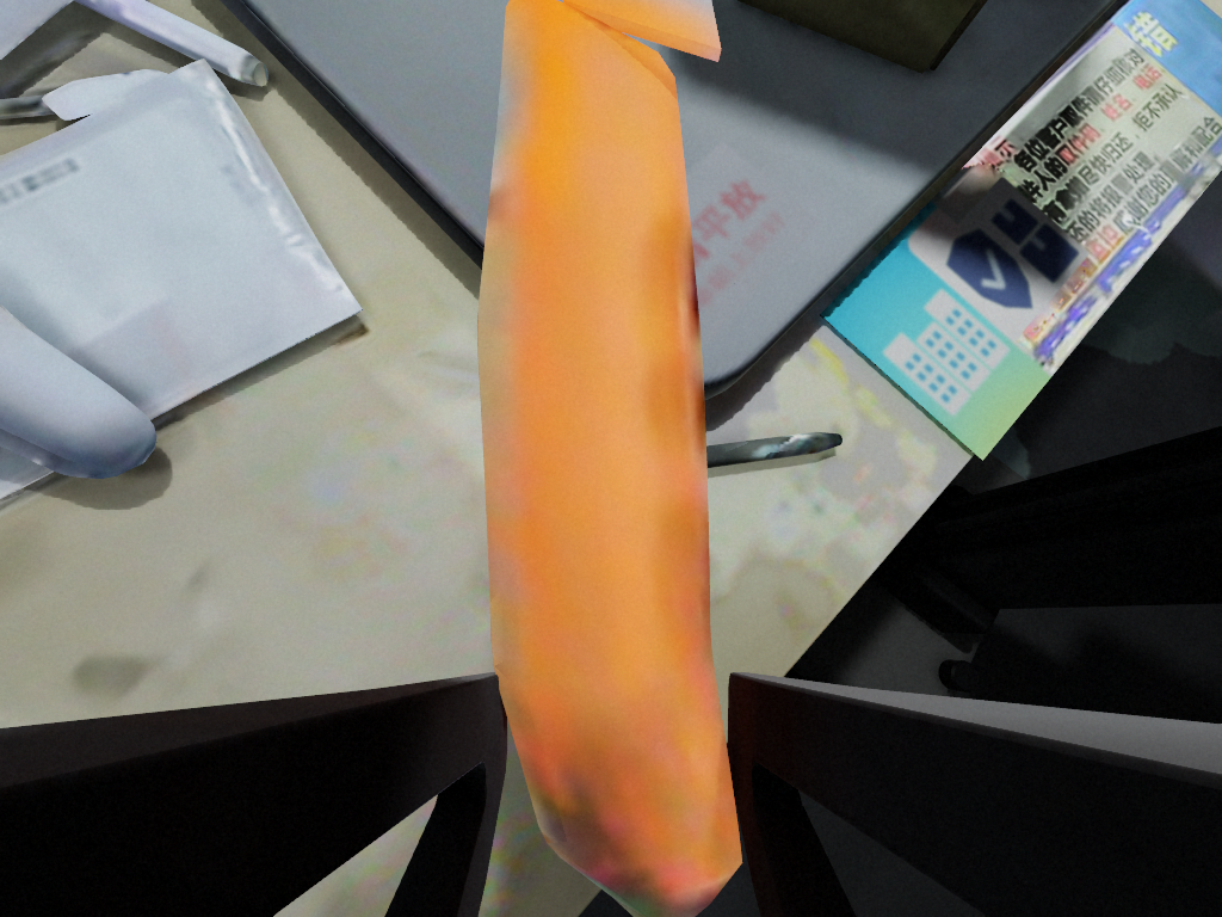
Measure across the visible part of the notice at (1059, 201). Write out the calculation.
True span: about 10.5 cm
Edges: (990, 139), (1138, 272)
Span in the image = sqrt((1138 - 990)^2 + (272 - 139)^2) = 199 px
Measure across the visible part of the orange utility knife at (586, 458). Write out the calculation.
True span: about 3.1 cm
Edges: (483, 461), (706, 455)
Span in the image = sqrt((706 - 483)^2 + (461 - 455)^2) = 223 px
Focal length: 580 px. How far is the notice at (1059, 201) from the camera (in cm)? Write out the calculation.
Depth = focal length * true span / span in the image = 580 * 10.5 / 199 = 30.6 cm
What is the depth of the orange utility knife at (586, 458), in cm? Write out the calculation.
Depth = focal length * true span / span in the image = 580 * 3.1 / 223 = 8.1 cm
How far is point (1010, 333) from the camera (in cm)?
28.4
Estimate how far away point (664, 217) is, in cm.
7.9
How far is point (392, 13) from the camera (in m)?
0.243
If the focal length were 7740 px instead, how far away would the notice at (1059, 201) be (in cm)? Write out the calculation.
Depth = focal length * true span / span in the image = 7740 * 10.5 / 199 = 408.4 cm
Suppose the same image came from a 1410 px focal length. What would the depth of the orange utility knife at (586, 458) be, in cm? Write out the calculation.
Depth = focal length * true span / span in the image = 1410 * 3.1 / 223 = 19.6 cm
